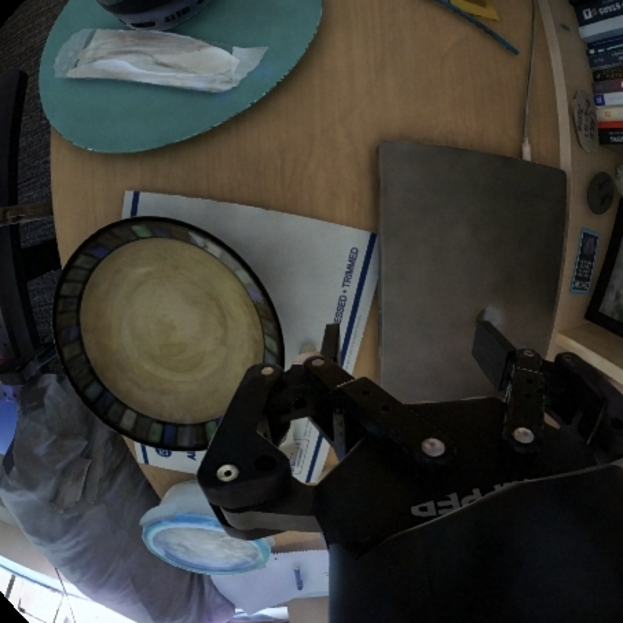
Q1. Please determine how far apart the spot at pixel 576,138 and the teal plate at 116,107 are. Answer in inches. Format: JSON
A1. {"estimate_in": 19.4}

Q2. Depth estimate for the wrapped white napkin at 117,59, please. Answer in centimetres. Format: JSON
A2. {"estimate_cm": 16.0}

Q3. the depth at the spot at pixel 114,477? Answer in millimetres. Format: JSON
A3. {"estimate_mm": 316}

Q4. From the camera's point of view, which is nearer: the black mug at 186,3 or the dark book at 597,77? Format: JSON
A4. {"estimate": "black mug"}

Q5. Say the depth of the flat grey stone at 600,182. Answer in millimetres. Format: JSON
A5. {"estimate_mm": 237}

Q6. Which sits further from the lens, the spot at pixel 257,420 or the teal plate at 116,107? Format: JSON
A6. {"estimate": "teal plate at 116,107"}

